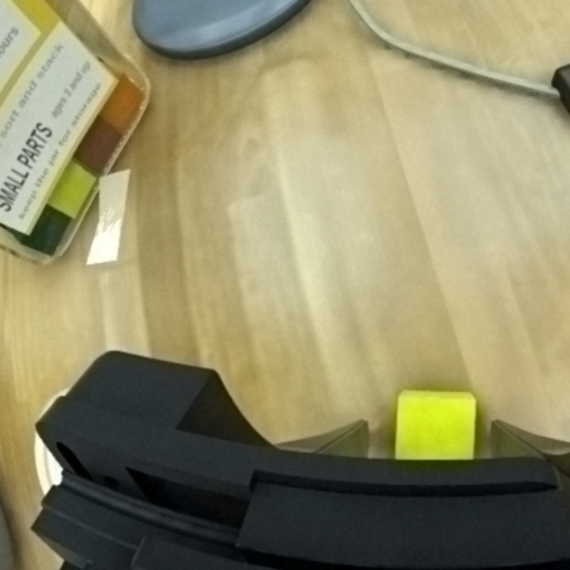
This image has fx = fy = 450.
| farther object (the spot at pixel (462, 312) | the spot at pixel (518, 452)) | The spot at pixel (462, 312). |
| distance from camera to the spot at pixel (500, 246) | 16.2 centimetres. |
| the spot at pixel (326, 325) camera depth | 18.1 centimetres. |
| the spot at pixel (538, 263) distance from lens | 15.6 centimetres. |
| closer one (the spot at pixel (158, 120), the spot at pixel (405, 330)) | The spot at pixel (405, 330). |
